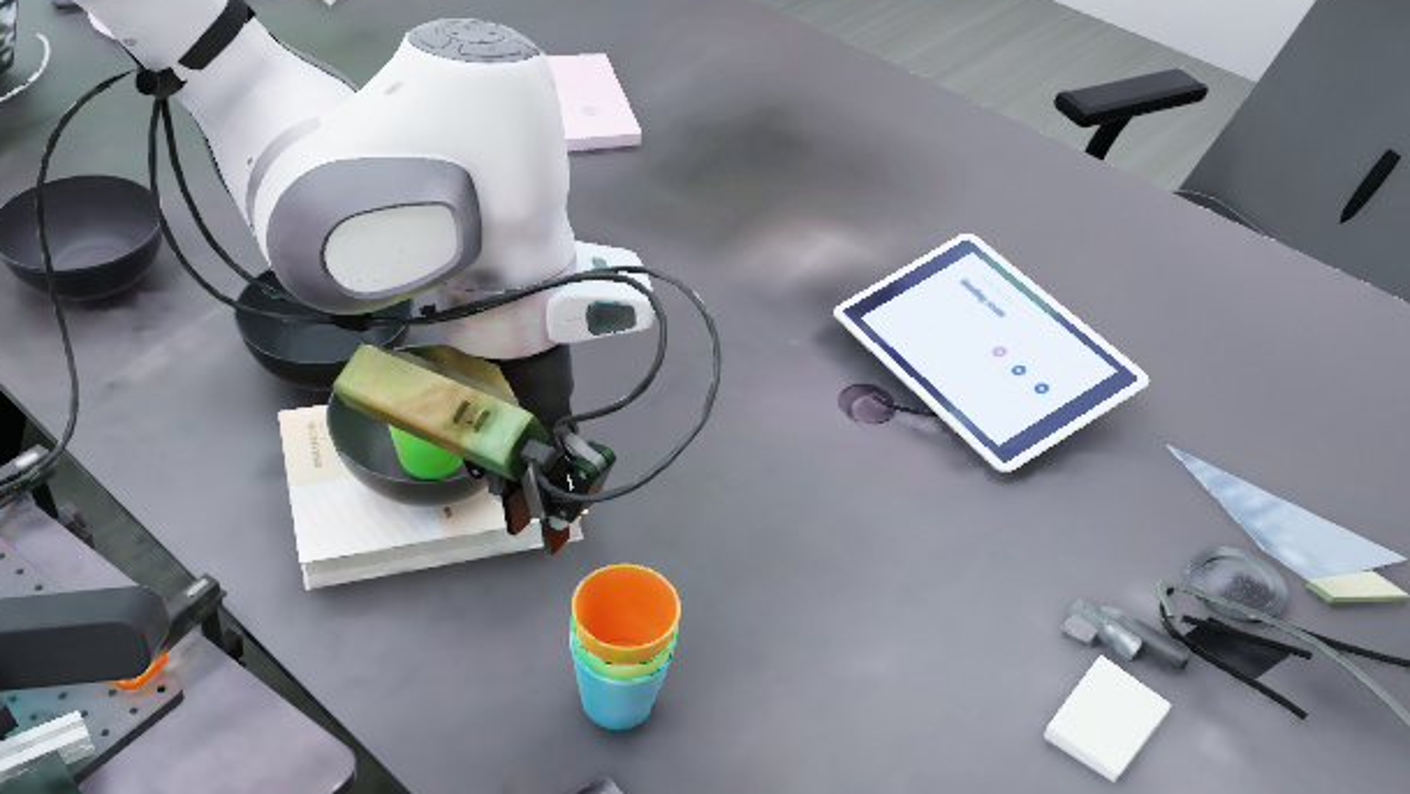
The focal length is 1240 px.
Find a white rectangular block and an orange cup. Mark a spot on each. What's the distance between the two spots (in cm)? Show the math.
White rectangular block: pixel (1103, 737), depth: about 97.8 cm
Orange cup: pixel (626, 607), depth: about 95.0 cm
Offset across the image: about 39.1 cm
Depth offset = 97.8 - 95.0 = 2.8 cm
Distance = sqrt(offset across the image^2 + depth offset^2) = sqrt(39.1^2 + 2.8^2) = 39.2 cm
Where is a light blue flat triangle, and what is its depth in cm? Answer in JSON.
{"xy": [1267, 515], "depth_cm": 116.2}
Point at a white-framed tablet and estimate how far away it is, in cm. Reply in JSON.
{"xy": [1031, 399], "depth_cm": 120.7}
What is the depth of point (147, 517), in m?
1.099
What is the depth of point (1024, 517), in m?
1.149
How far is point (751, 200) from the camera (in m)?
1.477
